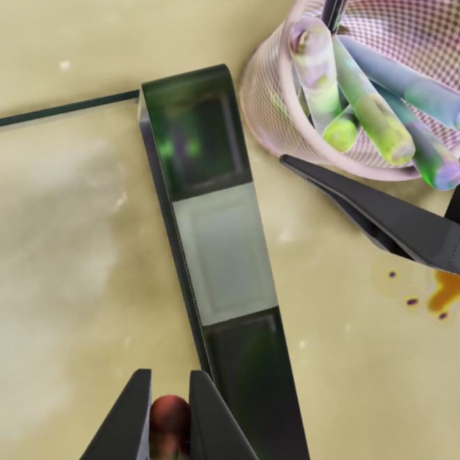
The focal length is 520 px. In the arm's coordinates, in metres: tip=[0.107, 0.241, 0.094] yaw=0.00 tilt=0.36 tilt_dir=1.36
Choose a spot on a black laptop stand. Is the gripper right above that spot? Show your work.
Black laptop stand: at (182, 147)
Where the gripper would land: (146, 243)
Error right in the image ≈ 0.006 m
Error up in the image ≈ 0.051 m
Image right, in the arm's axes = (cos(yaw), sin(yaw)) = (cos(0.00), sin(0.00)) = (1.000, 0.000)
Image up, in the arm's axes = (-sin(yaw), cos(yaw)) = (0.000, 1.000)
Move = error right × image right + error up × image up = 0.006 × (1.000, 0.000) + 0.051 × (0.000, 1.000) = (0.006, 0.051) m
Goal = tip + move = (0.107, 0.241) + (0.006, 0.051) = (0.113, 0.292) m
Distance to move = √(0.006² + 0.051²) = 0.051 m
Lined up (within 0.02 m)? 0.051 ≥ 0.02, so no
